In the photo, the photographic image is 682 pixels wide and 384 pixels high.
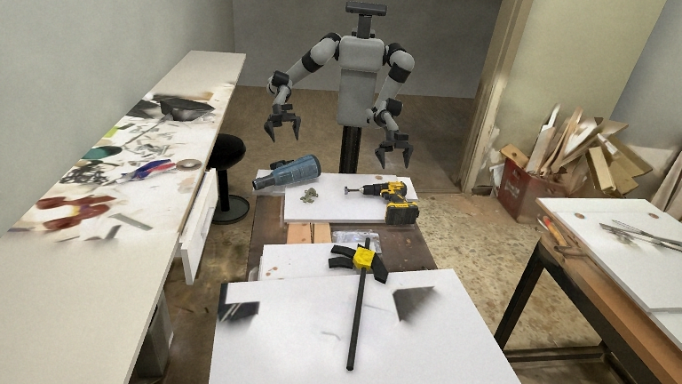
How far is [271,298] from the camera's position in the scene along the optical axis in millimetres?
960

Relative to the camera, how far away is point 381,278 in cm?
103.5

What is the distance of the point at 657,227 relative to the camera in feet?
4.47

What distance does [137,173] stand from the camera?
1149 millimetres

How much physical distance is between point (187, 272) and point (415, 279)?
2.010 ft

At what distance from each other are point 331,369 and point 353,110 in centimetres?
128.4

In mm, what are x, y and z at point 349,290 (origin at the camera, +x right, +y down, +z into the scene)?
(22, 261, 1007)

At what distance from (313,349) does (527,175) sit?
2.29m

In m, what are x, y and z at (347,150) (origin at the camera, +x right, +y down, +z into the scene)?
(0.037, -0.228, 2.088)

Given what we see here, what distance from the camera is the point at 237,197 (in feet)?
8.72

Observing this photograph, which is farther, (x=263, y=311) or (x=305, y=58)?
(x=305, y=58)

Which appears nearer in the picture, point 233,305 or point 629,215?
point 233,305

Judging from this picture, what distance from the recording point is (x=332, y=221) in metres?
1.36

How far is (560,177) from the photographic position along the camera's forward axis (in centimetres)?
268.9

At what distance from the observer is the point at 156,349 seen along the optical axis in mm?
1463

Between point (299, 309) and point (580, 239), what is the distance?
0.96m

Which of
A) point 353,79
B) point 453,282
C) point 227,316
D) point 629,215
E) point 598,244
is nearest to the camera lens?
point 227,316

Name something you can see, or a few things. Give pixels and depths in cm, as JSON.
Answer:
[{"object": "white drawer", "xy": [204, 194], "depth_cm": 115.3}, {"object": "yellow black cordless drill", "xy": [395, 210], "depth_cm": 132.4}, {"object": "yellow black bar clamp", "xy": [361, 262], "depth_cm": 107.0}, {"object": "white panel", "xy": [650, 283], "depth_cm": 110.0}, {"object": "dark grey angular block", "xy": [185, 108], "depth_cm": 152.4}]
